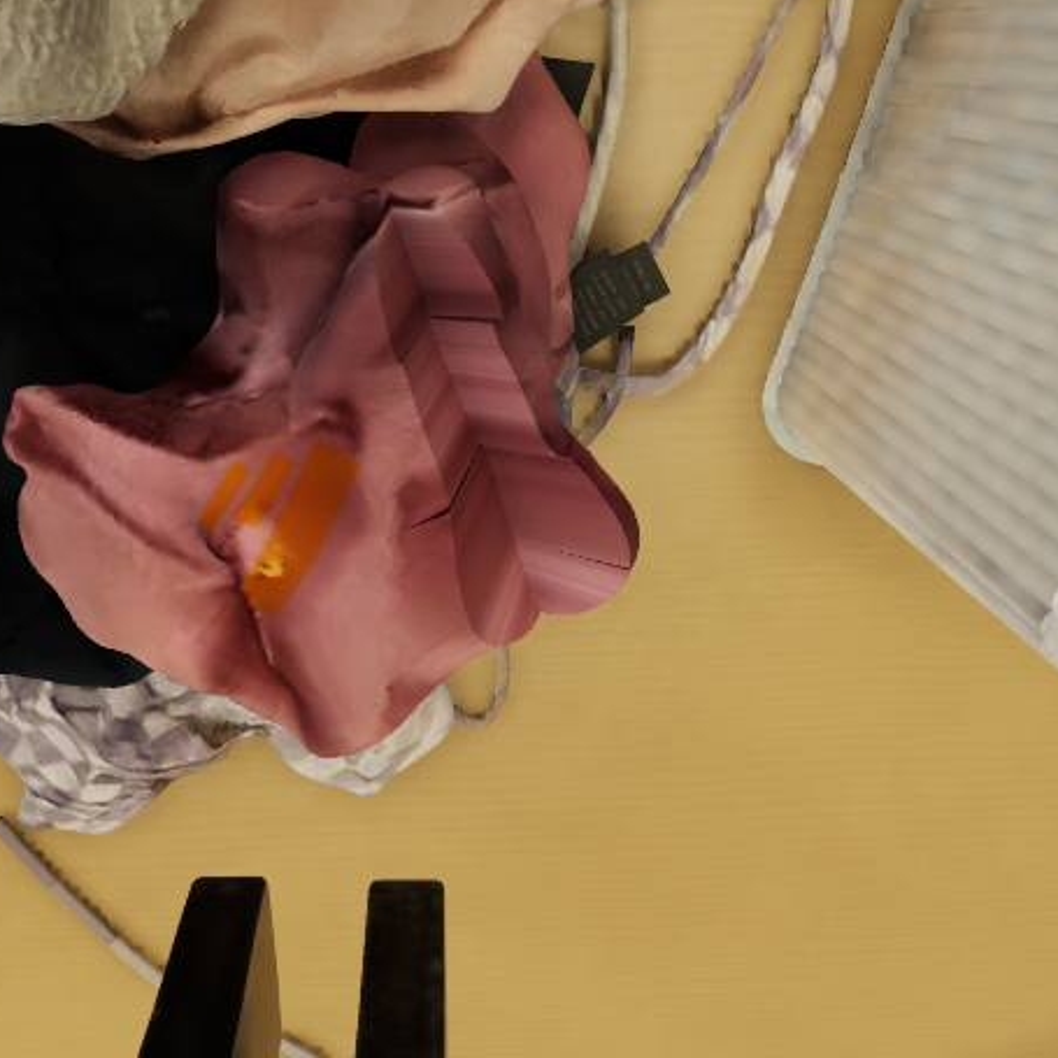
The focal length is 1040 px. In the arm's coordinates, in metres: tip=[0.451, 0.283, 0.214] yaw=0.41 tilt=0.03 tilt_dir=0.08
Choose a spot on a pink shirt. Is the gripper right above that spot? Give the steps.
Pink shirt: at (256, 552)
Spot straight below the gripper: (374, 443)
Offset right in the picture ≈ -0.029 m
Offset up in the picture ≈ -0.028 m
Picture right, in the arm's axes = (cos(yaw), sin(yaw)) = (cos(0.41), sin(0.41)) = (0.917, 0.399)
Picture up, in the arm's axes = (-sin(yaw), cos(yaw)) = (-0.399, 0.917)
Move = offset right × picture right + offset up × picture up = -0.029 × (0.917, 0.399) + (-0.028) × (-0.399, 0.917) = (-0.015, -0.037) m
Goal = tip + move = (0.451, 0.283) + (-0.015, -0.037) = (0.436, 0.246) m
Distance to move = √((-0.015)² + (-0.037)²) = 0.040 m
Lined up (within 0.02 m)? 0.040 ≥ 0.02, so no
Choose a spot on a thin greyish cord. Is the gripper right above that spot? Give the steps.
Thin greyish cord: at (5, 831)
Spot straight below the gripper: (374, 443)
Offset right in the picture ≈ -0.153 m
Offset up in the picture ≈ -0.199 m
Picture right, in the arm's axes = (cos(yaw), sin(yaw)) = (cos(0.41), sin(0.41)) = (0.917, 0.399)
Picture up, in the arm's axes = (-sin(yaw), cos(yaw)) = (-0.399, 0.917)
Move = offset right × picture right + offset up × picture up = -0.153 × (0.917, 0.399) + (-0.199) × (-0.399, 0.917) = (-0.061, -0.244) m
Goal = tip + move = (0.451, 0.283) + (-0.061, -0.244) = (0.390, 0.039) m
Distance to move = √((-0.061)² + (-0.244)²) = 0.252 m
Lined up (within 0.02 m)? 0.252 ≥ 0.02, so no
